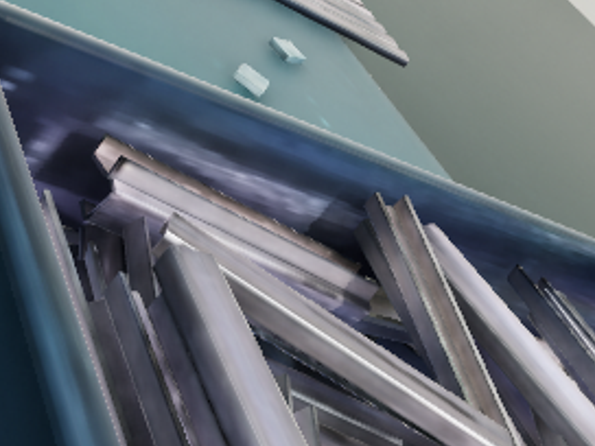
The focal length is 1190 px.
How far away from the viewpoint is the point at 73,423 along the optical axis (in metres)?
0.14

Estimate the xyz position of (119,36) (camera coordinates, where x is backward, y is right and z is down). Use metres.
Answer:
(-0.363, -0.055, -0.058)

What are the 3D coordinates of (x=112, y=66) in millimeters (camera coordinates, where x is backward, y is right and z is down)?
(-226, -35, -30)

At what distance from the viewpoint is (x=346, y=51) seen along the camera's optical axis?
1.650 feet

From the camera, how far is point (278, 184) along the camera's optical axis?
26.4 cm

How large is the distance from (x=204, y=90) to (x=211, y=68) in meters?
0.15

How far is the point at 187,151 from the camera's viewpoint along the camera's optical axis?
0.812 ft

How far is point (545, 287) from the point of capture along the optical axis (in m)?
0.30

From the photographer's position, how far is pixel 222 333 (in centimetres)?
17.2

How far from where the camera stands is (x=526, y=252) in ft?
1.04

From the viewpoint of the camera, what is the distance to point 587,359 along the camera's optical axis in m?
0.27

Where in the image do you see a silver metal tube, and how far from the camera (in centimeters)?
[197,302], 17.5 centimeters
